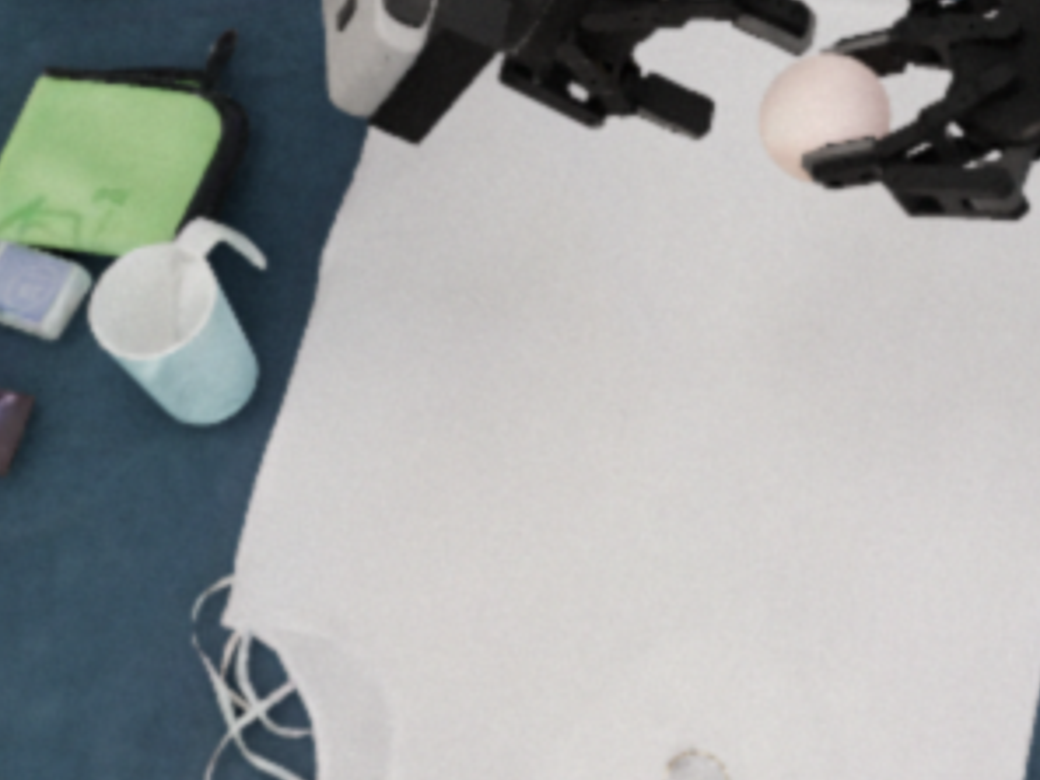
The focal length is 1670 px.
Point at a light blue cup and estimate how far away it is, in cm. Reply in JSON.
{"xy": [187, 372], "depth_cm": 96.5}
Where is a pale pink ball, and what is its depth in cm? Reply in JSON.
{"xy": [796, 113], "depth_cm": 77.2}
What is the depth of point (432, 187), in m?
1.08
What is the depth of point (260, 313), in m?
1.06
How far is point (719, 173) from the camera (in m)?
1.04
